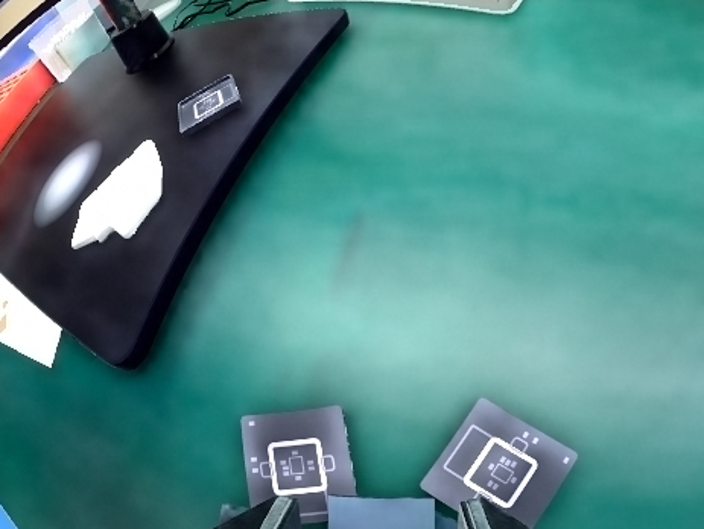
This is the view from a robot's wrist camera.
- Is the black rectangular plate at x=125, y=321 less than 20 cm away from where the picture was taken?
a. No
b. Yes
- b.
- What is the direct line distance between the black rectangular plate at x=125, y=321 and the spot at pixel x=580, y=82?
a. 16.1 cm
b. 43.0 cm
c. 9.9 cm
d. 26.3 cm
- d.
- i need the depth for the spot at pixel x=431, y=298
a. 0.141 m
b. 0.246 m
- a.
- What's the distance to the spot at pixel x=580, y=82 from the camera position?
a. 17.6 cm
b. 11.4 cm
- a.
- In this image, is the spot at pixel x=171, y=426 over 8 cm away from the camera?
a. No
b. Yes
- b.
